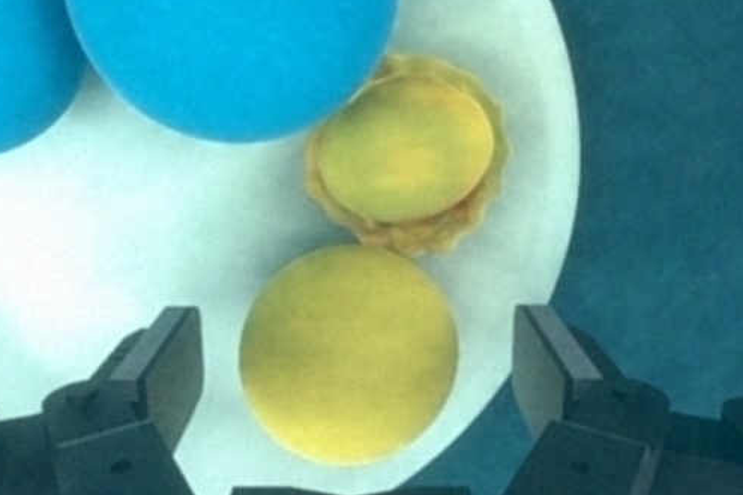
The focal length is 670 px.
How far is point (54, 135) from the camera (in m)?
0.162
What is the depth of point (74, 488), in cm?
7.7
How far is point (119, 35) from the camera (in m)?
0.107
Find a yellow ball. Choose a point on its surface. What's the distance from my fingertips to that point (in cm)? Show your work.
Where the fingertips would meet: at (357, 343), depth ~ 15.3 cm
Yellow ball: at (374, 384), depth ~ 13.2 cm
Ahead = object depth - fingertip depth = 13.2 - 15.3 = -2.1 cm
Right of the fingertips ~ 0.3 cm
Down from the fingertips ~ 0.3 cm
Distance = sqrt(ahead**2 + right**2 + down**2) = sqrt((-2.1)**2 + 0.3**2 + 0.3**2) = 2.1 cm
